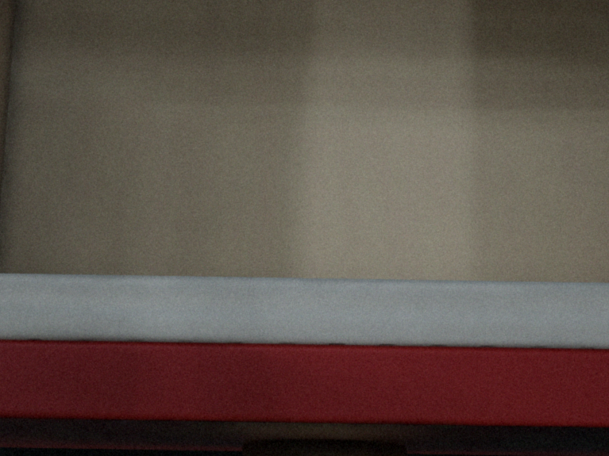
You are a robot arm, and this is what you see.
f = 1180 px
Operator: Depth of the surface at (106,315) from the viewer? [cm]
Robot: 9.6
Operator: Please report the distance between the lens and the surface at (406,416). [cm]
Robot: 9.4
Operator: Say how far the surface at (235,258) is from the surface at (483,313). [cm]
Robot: 9.0
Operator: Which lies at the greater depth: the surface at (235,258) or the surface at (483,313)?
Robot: surface at (235,258)
